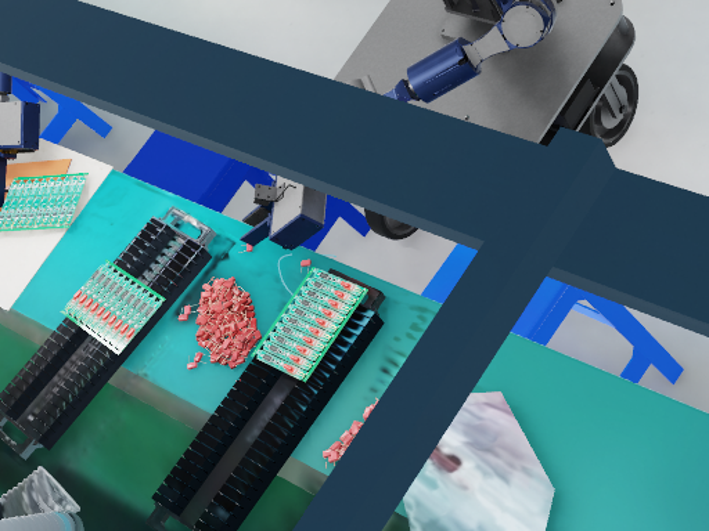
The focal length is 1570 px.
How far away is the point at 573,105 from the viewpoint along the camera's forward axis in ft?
9.659

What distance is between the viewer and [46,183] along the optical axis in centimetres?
280.5

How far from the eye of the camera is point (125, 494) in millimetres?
2369

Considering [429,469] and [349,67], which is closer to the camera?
[429,469]

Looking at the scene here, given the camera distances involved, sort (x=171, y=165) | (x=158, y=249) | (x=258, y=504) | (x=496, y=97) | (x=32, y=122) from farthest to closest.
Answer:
(x=171, y=165) > (x=496, y=97) > (x=32, y=122) > (x=158, y=249) > (x=258, y=504)

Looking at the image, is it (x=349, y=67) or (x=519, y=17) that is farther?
(x=349, y=67)

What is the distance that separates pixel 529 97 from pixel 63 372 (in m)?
1.016

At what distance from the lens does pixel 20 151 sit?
9.212 ft

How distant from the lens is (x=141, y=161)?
3.224 m

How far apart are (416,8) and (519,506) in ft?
4.703

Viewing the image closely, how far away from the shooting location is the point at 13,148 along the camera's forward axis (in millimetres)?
2787

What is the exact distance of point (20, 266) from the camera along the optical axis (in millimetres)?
2740

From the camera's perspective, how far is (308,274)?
94.55 inches

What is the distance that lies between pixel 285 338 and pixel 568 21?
1008 millimetres

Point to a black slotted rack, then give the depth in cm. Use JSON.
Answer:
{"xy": [272, 429], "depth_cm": 227.3}

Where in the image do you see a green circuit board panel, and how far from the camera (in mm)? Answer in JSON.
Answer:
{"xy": [36, 190], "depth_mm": 2806}

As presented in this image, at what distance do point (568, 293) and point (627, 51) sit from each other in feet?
2.030

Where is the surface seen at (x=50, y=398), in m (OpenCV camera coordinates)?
(-0.481, 0.212, 2.495)

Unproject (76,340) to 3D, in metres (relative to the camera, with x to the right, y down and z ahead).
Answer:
(-0.451, 0.122, 2.556)
